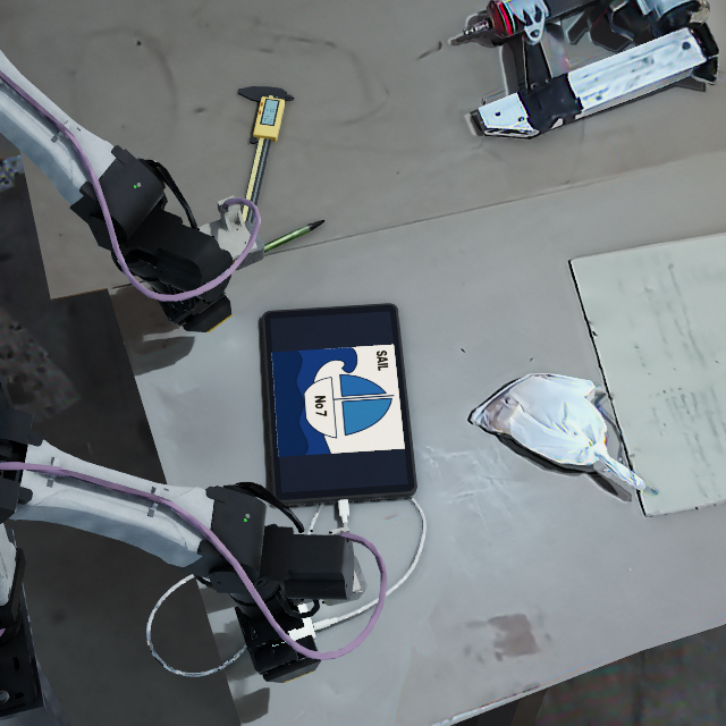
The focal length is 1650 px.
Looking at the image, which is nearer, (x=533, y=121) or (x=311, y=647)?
(x=311, y=647)

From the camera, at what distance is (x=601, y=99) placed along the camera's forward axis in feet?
6.858

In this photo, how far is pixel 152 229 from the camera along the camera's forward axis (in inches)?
67.35

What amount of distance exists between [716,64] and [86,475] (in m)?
1.092

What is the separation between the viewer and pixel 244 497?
1.502 m

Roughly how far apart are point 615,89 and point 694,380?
1.331ft

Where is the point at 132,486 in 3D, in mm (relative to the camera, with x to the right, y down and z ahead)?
(-202, 108, 1447)

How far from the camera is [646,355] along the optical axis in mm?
1953

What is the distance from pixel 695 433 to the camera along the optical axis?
190.6 cm

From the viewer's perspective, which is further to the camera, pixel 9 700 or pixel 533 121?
pixel 533 121

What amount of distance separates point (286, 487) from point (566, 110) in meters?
0.617

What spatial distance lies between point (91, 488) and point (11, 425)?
86 millimetres

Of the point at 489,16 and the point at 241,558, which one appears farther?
the point at 489,16

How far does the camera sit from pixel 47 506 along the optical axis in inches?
55.22

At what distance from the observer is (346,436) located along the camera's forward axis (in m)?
1.887

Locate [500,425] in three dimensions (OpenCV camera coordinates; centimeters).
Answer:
(15.8, 7.2, 189.7)

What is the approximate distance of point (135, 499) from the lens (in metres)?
1.442
